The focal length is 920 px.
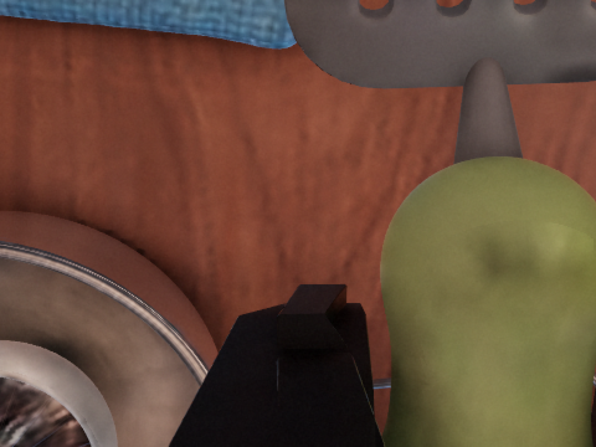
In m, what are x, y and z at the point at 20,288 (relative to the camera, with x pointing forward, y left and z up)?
(0.192, 0.058, -0.014)

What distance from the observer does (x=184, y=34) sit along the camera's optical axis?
173mm

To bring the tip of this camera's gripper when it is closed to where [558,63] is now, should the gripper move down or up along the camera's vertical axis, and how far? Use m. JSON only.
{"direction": "up", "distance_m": 0.030}

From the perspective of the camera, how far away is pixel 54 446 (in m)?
0.175

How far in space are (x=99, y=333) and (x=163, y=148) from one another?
0.044 m

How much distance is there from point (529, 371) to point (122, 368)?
144mm

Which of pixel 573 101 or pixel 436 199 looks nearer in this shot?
pixel 436 199

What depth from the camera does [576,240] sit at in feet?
0.217

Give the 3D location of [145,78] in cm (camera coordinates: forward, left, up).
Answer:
(17.7, 2.9, 2.8)

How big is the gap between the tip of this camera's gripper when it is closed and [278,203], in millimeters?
103

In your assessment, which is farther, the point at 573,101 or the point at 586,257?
the point at 573,101

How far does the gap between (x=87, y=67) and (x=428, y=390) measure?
0.123m

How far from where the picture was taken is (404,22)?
0.073 meters

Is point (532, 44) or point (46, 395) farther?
point (46, 395)

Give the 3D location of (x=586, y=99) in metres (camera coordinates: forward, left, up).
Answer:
(0.178, -0.056, 0.024)

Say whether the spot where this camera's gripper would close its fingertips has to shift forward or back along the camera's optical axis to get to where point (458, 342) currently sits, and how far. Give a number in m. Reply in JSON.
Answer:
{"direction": "back", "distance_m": 0.020}

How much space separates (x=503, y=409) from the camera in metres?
0.070

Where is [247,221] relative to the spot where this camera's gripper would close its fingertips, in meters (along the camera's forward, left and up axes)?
(0.100, 0.027, 0.018)

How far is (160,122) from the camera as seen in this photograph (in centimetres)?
18.0

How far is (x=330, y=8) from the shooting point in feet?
0.237

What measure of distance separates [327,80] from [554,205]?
11.4 centimetres

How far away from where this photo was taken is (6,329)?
0.196m

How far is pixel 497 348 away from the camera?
6.7cm

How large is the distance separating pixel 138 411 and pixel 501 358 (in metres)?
0.148
